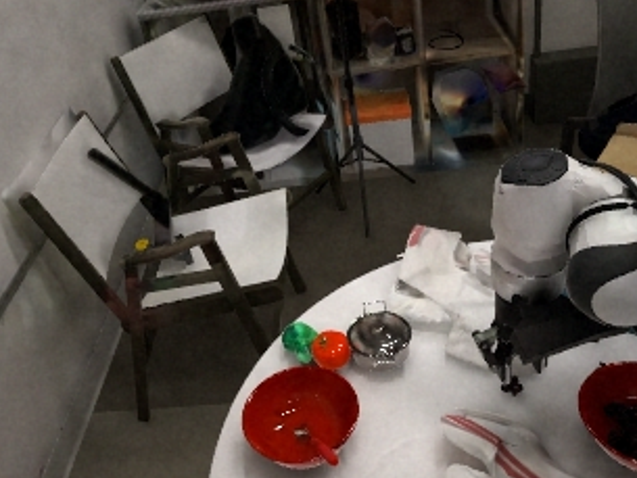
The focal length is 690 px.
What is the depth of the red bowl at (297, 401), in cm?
93.0
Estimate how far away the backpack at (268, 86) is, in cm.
240.3
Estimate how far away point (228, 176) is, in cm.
209.3
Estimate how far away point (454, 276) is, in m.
1.131
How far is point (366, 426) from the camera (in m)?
0.960
